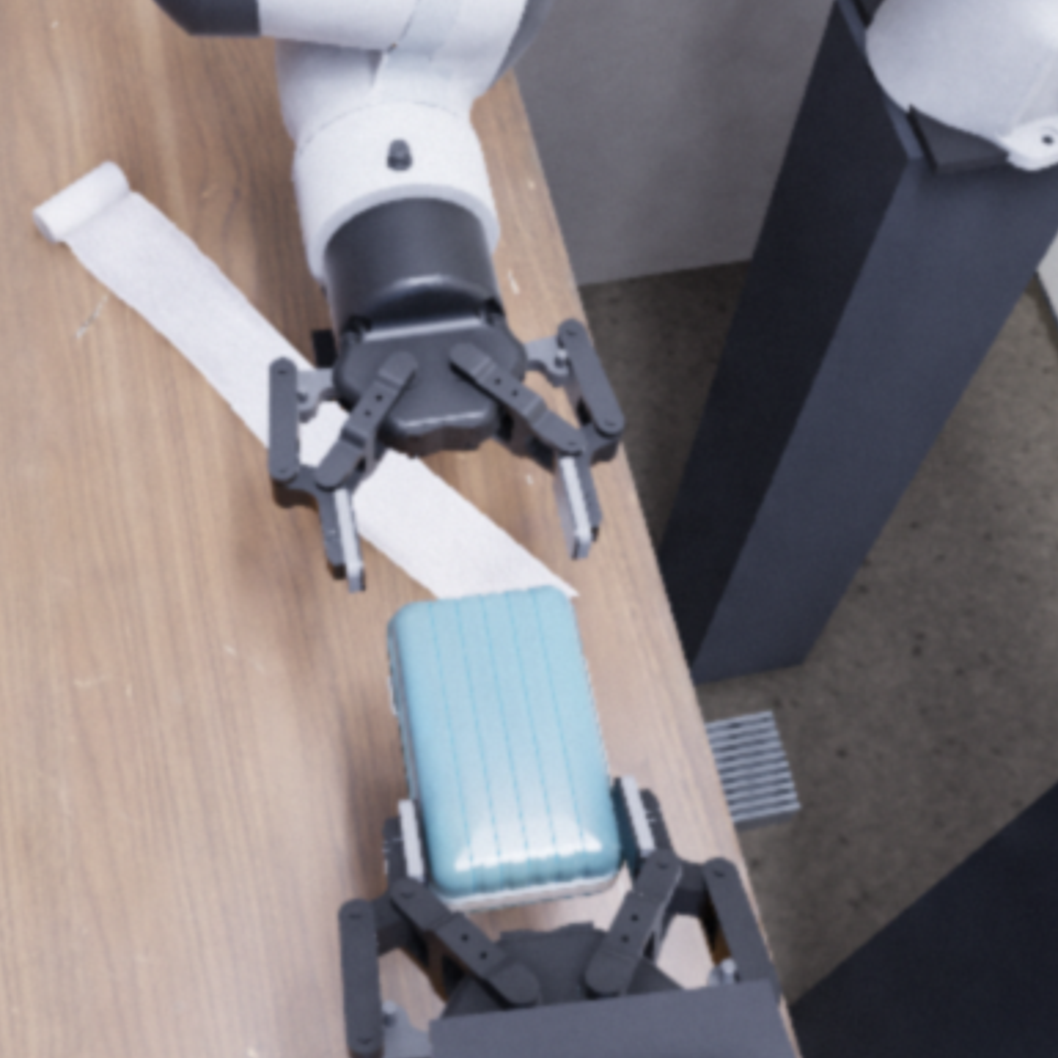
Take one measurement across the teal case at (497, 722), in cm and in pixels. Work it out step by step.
Physical size ≈ 11.8 cm
Opposite edges: (473, 593), (533, 903)
Size in pixels = √((533 − 473)² + (903 − 593)²) = 316 px
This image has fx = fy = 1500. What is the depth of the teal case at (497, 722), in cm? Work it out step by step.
Distance from the camera = focal length × physical size / size in pixels = 1500 × 11.8 / 316 = 56.0 cm
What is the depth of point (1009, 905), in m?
0.962
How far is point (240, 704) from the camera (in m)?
0.745
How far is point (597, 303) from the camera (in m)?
1.928
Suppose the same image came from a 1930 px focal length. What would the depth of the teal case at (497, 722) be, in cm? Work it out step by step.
Distance from the camera = focal length × physical size / size in pixels = 1930 × 11.8 / 316 = 72.1 cm
